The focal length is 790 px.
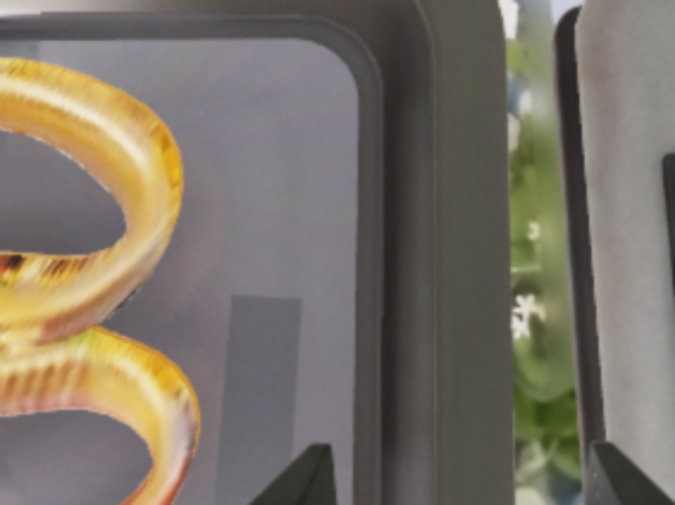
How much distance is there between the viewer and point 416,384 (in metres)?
0.139

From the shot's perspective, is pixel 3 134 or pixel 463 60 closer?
pixel 463 60

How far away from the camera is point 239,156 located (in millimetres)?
159

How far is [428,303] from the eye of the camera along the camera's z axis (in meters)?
0.137

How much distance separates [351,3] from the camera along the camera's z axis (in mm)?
154

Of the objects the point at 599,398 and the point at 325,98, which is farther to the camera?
the point at 599,398

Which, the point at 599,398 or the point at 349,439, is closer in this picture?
the point at 349,439

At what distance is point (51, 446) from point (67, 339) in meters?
0.024

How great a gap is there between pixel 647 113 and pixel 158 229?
0.398m

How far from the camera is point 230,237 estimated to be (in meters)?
0.157

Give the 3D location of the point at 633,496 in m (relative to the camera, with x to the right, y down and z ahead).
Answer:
(0.033, 0.027, 0.087)

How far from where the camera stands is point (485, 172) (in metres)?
0.136

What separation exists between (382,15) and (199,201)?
51 millimetres

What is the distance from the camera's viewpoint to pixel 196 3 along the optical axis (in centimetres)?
16.1

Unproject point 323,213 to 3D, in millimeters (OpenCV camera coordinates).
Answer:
(-2, -8, 156)

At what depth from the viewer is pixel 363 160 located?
0.511 feet
